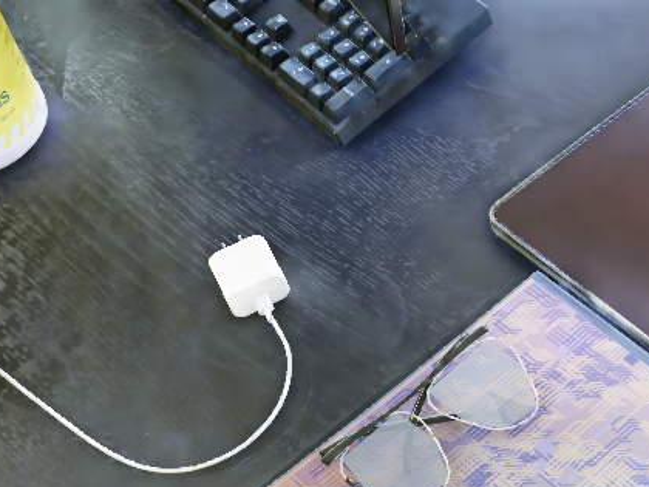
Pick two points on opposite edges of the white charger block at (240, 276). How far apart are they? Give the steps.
Actual size ≈ 4.2 cm
Endpoints: (219, 287), (274, 259)
Apparent size = sqrt((274 - 219)^2 + (287 - 259)^2) = 62 px
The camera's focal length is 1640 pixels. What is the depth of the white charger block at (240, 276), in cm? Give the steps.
Depth = focal length * actual size / apparent size = 1640 * 4.2 / 62 = 111.1 cm
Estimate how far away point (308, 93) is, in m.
1.221
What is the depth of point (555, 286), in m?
1.054
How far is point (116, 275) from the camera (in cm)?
117.2
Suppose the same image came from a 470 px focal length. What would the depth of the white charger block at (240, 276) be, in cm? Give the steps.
Depth = focal length * actual size / apparent size = 470 * 4.2 / 62 = 31.8 cm
